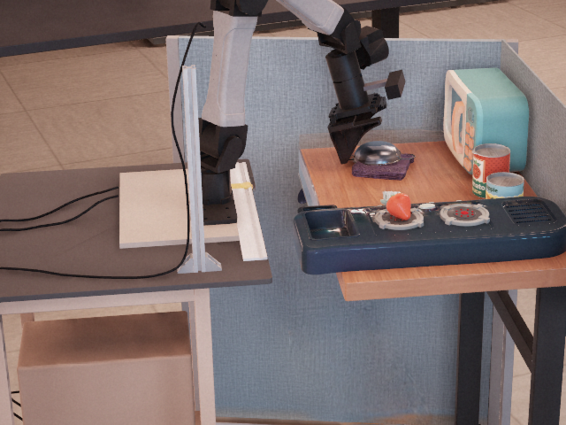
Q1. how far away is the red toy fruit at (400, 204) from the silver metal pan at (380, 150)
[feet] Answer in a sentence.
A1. It comes to 1 foot.

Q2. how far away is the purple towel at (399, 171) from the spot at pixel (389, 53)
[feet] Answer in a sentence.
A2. It comes to 1 foot.

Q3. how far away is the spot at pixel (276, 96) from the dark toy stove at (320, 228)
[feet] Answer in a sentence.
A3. It comes to 2 feet.

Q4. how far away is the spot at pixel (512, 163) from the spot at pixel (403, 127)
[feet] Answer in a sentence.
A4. It comes to 1 foot.

